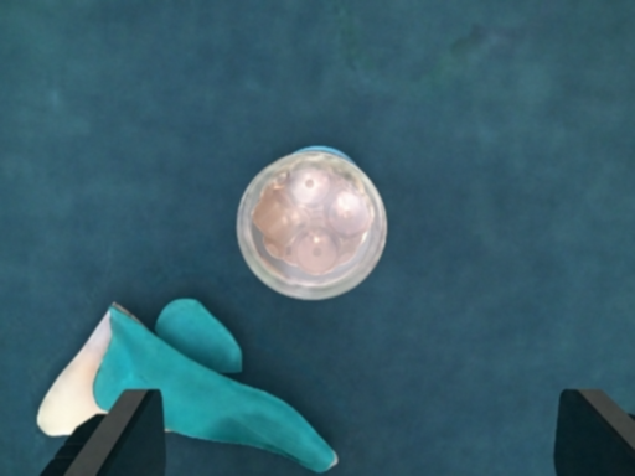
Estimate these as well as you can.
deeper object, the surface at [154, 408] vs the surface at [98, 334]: surface at [98, 334]
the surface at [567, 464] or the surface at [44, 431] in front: surface at [567, 464]
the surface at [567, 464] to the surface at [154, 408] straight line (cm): 8.6
